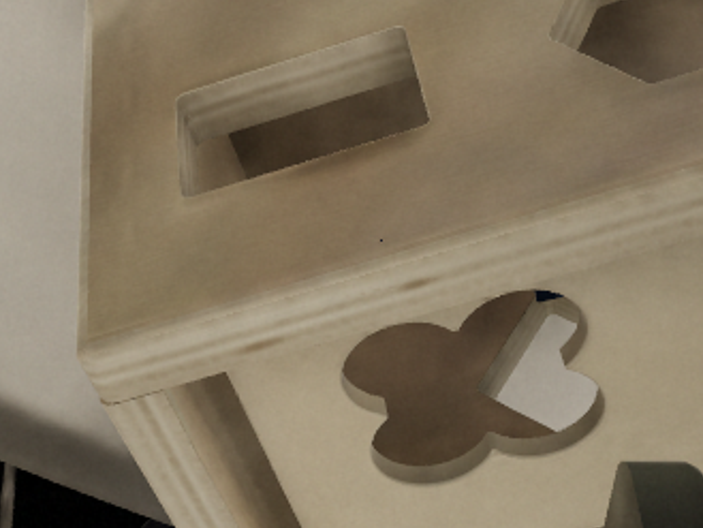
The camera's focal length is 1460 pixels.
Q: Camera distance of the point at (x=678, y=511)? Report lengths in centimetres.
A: About 11.8cm.
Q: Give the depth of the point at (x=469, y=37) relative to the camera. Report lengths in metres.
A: About 0.231m.
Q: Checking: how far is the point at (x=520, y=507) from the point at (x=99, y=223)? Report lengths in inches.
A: About 3.5in.
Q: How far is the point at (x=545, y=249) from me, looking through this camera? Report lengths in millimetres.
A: About 199mm.
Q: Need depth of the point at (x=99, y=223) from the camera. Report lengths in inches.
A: About 8.8in.
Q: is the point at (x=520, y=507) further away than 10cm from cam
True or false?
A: True.
